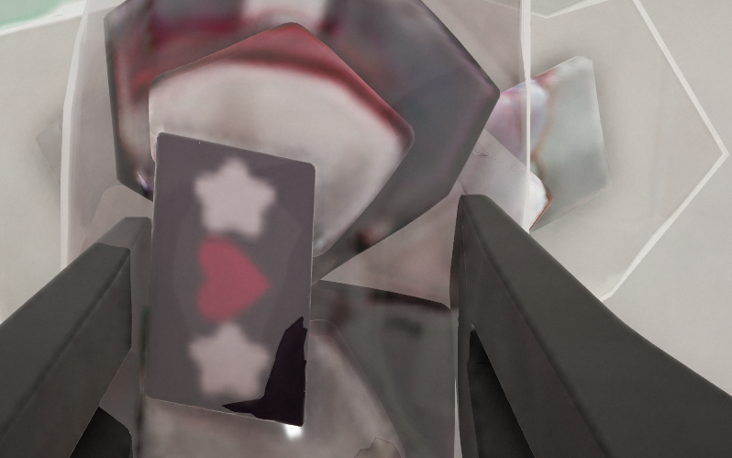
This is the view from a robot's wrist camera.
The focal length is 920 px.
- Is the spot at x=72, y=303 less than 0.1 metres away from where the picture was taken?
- yes
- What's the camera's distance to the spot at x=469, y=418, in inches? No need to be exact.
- 4 inches
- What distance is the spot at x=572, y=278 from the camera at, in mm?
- 77 millimetres
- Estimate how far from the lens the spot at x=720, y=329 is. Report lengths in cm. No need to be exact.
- 16 centimetres
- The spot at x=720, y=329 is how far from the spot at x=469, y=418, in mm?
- 80 millimetres
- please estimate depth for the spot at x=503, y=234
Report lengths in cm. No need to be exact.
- 9 centimetres
